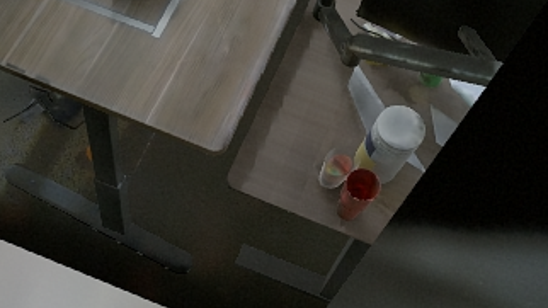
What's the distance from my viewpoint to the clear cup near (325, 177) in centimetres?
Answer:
175 centimetres
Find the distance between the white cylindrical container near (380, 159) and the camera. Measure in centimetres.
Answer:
170 centimetres
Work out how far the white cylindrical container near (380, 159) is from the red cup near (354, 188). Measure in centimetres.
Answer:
9 centimetres
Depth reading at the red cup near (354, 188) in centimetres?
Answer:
175 centimetres
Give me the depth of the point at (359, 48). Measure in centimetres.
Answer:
174 centimetres
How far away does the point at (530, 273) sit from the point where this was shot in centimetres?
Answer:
155 centimetres
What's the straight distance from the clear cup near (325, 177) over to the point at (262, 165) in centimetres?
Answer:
15 centimetres
